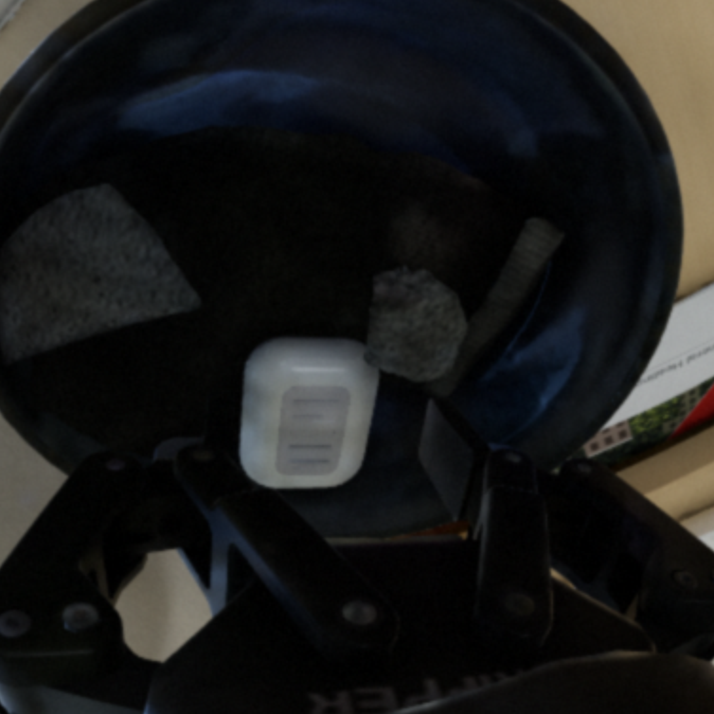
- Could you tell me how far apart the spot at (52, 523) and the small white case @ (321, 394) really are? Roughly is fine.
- 10 cm
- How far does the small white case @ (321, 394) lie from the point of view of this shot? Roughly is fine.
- 17 cm
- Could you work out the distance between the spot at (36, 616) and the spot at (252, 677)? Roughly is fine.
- 3 cm
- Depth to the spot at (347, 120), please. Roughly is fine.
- 14 cm
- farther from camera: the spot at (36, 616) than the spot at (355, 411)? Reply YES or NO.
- NO
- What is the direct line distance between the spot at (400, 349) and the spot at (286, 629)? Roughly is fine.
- 9 cm
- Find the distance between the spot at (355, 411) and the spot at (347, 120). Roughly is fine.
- 9 cm
